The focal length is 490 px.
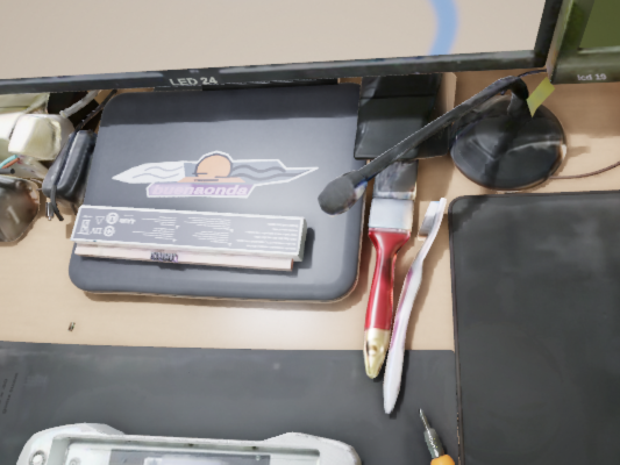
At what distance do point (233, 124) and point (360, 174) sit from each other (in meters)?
0.177

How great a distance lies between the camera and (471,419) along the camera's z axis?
358mm

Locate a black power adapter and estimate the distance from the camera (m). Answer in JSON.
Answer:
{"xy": [73, 170], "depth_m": 0.476}

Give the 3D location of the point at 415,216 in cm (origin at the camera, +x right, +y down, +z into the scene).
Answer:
(9.4, -1.4, 43.1)

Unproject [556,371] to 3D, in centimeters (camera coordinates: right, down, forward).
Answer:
(18.4, 10.4, 35.9)

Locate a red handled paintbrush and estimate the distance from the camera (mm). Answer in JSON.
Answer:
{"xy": [396, 210], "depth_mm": 422}

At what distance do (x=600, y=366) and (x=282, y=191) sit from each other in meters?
0.285

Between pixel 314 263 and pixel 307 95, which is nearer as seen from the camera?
pixel 314 263

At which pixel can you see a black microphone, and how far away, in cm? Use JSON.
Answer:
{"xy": [491, 138], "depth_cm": 41.6}

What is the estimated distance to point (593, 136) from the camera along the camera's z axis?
0.429 meters

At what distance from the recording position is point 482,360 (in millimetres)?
372

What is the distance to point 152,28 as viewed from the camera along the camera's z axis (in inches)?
14.10

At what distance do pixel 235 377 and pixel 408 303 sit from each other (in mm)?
152

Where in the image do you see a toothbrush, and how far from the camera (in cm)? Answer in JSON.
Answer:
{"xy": [432, 220], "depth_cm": 40.5}

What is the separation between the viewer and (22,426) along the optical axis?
42.1 centimetres

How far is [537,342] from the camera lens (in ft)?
1.212

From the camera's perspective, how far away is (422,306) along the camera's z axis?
0.400m

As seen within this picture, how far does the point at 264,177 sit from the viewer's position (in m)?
0.438

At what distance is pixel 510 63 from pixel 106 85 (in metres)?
0.317

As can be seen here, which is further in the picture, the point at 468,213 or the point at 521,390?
the point at 468,213
